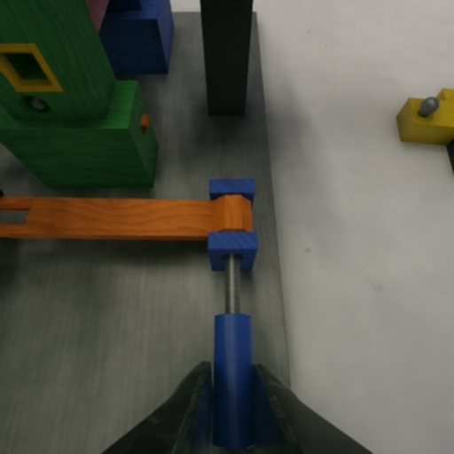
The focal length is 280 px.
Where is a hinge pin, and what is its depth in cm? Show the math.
Pixel: (232, 353)
Endpoints: (213, 351), (252, 351)
Size in the image = 252 - 213 = 39 px
Actual size ≈ 1.4 cm
Distance from the camera = focal length · actual size / size in the image = 280 · 1.4 / 39 = 10.1 cm
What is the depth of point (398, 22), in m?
0.243
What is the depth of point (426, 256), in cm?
14.9
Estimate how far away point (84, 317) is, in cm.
12.8
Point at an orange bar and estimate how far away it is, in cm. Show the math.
Pixel: (104, 222)
Endpoints: (25, 218), (251, 216)
Size in the image = √((251 - 25)² + (218 - 216)²) = 226 px
Actual size ≈ 9.6 cm
Distance from the camera = focal length · actual size / size in the image = 280 · 9.6 / 226 = 11.9 cm
